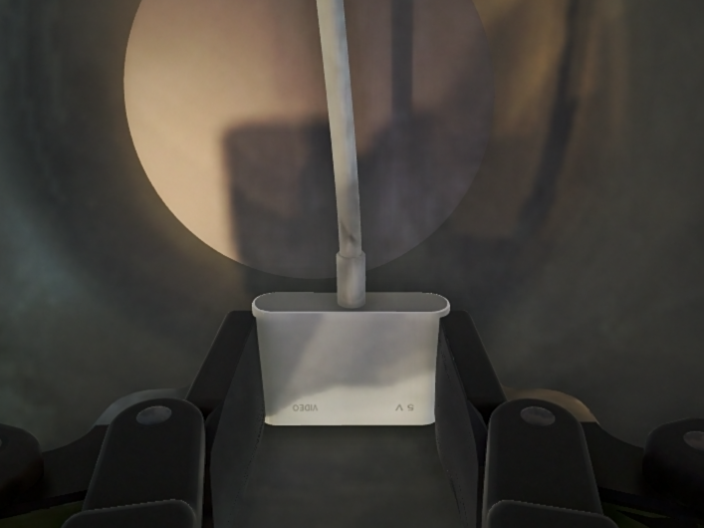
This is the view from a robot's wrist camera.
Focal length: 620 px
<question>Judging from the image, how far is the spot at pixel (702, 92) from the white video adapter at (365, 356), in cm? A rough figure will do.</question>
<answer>8 cm or so.</answer>
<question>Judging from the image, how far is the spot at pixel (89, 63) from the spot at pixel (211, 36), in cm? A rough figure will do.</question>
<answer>3 cm or so.</answer>
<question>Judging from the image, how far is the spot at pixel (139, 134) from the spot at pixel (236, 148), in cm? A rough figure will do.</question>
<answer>2 cm or so.</answer>
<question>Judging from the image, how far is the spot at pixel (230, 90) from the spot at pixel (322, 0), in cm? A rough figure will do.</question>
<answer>5 cm or so.</answer>
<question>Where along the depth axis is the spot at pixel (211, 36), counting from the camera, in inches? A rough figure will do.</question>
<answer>Maybe 5 in.</answer>
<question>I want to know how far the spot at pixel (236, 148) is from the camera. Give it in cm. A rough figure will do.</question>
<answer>14 cm from the camera.</answer>
